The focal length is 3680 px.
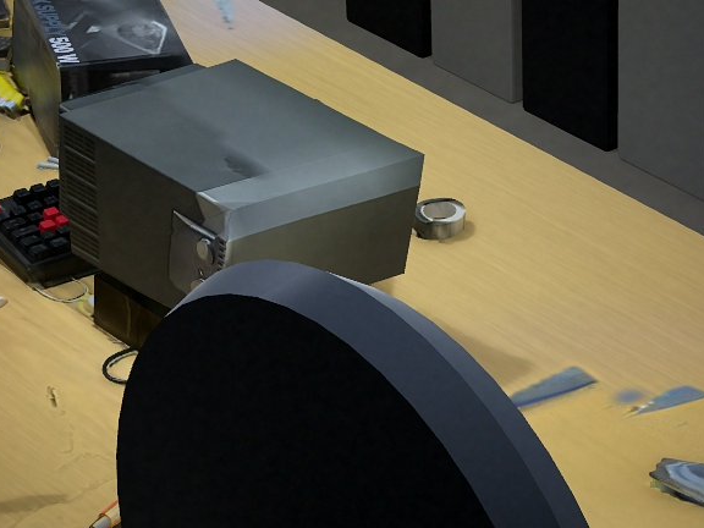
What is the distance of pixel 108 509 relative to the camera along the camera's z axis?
3335 millimetres

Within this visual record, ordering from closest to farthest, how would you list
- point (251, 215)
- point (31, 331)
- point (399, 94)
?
point (251, 215) → point (31, 331) → point (399, 94)

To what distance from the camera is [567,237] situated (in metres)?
3.796

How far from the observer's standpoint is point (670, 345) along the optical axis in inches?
141.65

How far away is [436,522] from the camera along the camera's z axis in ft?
6.412

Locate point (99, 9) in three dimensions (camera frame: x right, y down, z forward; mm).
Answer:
(-278, -281, 4056)

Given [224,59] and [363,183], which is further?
[224,59]

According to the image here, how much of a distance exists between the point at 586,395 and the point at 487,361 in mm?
116

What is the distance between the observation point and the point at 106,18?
4.033 metres

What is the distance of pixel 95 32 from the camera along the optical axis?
157.64 inches

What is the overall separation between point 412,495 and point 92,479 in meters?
1.481

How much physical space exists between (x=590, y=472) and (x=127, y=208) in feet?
1.702

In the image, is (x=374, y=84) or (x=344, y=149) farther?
(x=374, y=84)

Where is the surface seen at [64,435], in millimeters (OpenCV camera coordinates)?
(-273, 163, 3487)

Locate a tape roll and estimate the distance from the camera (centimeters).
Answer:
(438, 209), 383.5 centimeters

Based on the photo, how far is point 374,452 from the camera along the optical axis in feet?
6.494

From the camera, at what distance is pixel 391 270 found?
11.733ft

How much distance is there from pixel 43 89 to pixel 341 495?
6.745ft
